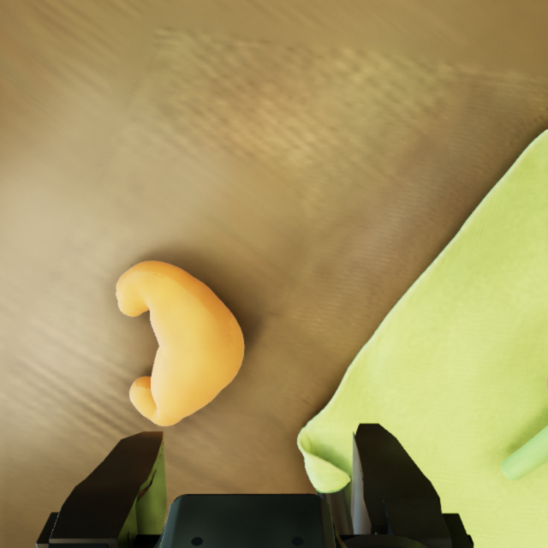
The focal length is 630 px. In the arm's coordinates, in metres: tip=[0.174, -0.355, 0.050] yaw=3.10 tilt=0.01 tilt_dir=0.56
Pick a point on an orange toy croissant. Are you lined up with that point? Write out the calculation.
Orange toy croissant: at (176, 300)
Going straight down, the gripper lands at: (263, 350)
Gap right in the image ≈ -0.030 m
Gap up in the image ≈ 0.028 m
Image right, in the arm's axes = (cos(yaw), sin(yaw)) = (cos(3.10), sin(3.10)) = (-0.999, 0.042)
Image up, in the arm's axes = (-sin(yaw), cos(yaw)) = (-0.042, -0.999)
Move = gap right × image right + gap up × image up = -0.030 × (-0.999, 0.042) + 0.028 × (-0.042, -0.999) = (0.029, -0.029) m
New position = tip + move = (0.174, -0.355) + (0.029, -0.029) = (0.203, -0.384) m
Distance to move = √(0.029² + (-0.029)²) = 0.041 m
Lined up (within 0.02 m)? 0.041 ≥ 0.02, so no
